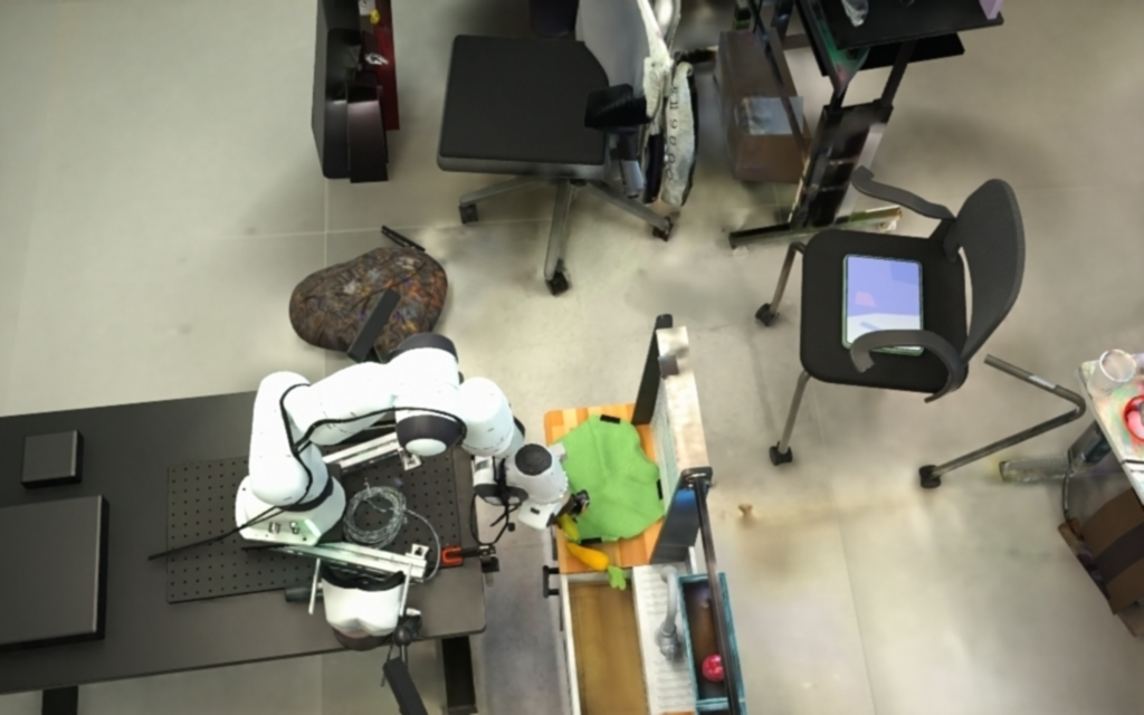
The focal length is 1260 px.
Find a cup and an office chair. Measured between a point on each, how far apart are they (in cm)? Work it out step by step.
Cup: at (1119, 363), depth: about 291.4 cm
Office chair: at (515, 129), depth: about 336.4 cm
Offset across the image: about 154.8 cm
Depth offset = 336.4 - 291.4 = 45.0 cm
Straight-line distance = sqrt(offset across the image^2 + depth offset^2) = sqrt(154.8^2 + 45.0^2) = 161.2 cm
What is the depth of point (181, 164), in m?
3.98
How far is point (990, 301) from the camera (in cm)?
296.1
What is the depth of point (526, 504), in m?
2.56
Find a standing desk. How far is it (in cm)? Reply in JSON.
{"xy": [899, 36], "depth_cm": 300.9}
